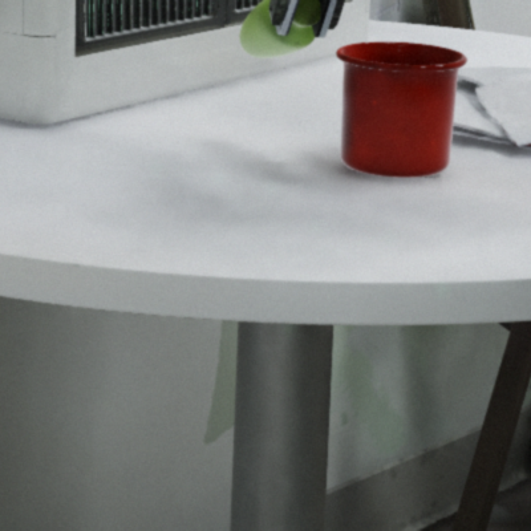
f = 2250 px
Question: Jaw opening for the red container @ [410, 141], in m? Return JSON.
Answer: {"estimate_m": 0.08}

